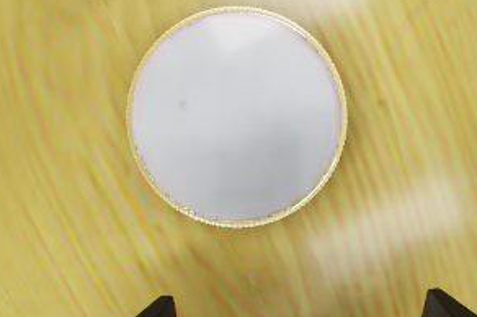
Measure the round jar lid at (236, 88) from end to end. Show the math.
Physical span ≈ 8.7 cm
Endpoints: (236, 6), (236, 227)
Span in the image = 227 - 6 = 221 px
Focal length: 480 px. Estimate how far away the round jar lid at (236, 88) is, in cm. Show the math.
Depth = focal length * physical span / span in the image = 480 * 8.7 / 221 = 18.9 cm
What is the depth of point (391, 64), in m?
0.196
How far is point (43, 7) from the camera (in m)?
0.186
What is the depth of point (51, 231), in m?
0.201
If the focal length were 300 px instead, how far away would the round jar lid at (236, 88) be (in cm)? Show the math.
Depth = focal length * physical span / span in the image = 300 * 8.7 / 221 = 11.8 cm
